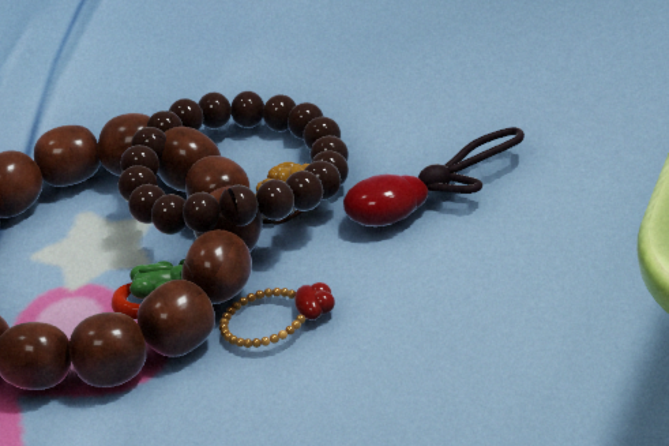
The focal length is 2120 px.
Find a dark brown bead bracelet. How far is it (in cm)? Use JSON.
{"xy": [290, 115], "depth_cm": 57.0}
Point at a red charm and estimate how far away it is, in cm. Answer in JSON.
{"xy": [378, 210], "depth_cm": 52.7}
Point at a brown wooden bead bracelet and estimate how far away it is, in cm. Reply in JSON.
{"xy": [115, 340], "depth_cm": 49.5}
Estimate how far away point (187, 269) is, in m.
0.51
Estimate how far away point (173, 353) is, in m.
0.50
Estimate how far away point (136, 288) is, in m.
0.52
